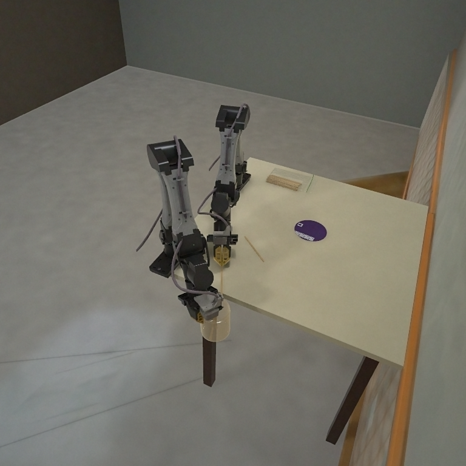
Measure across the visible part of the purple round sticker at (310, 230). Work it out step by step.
Actual size ≈ 11.7 cm
Edge pixels: (294, 230), (326, 230)
Size in pixels = 326 - 294 = 32 px
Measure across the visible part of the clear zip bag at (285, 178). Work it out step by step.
Actual size ≈ 20.1 cm
Edge pixels: (268, 175), (315, 184)
Size in pixels = √((315 - 268)² + (184 - 175)²) = 48 px
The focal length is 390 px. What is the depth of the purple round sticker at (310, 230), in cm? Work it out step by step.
Distance = focal length × actual size / size in pixels = 390 × 11.7 / 32 = 142.6 cm
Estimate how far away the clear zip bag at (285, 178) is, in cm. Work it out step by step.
Distance = focal length × actual size / size in pixels = 390 × 20.1 / 48 = 163.3 cm
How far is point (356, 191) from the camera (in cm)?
165.2
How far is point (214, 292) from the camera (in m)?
1.128
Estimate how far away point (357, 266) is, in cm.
131.5
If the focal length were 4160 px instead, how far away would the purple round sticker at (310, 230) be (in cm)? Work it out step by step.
Distance = focal length × actual size / size in pixels = 4160 × 11.7 / 32 = 1521.0 cm
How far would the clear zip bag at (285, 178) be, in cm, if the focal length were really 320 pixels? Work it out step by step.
Distance = focal length × actual size / size in pixels = 320 × 20.1 / 48 = 134.0 cm
